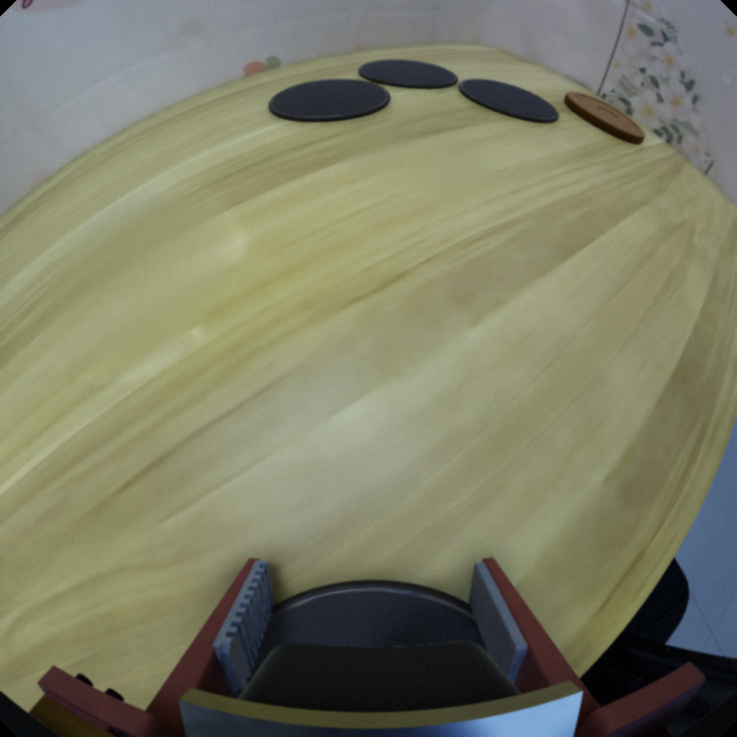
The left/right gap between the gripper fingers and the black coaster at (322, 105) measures 4.0 centimeters to the left.
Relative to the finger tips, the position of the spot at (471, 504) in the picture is higher.
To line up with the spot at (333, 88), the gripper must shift left.
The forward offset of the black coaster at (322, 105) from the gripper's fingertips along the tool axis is 15.6 centimeters.
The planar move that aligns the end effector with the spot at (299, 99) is 6.2 centimeters to the left and 30.3 centimeters up.
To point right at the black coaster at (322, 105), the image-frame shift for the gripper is up.
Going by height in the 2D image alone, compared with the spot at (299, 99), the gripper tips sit lower.
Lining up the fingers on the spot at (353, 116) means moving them 1.3 centimeters to the left and 26.4 centimeters up.
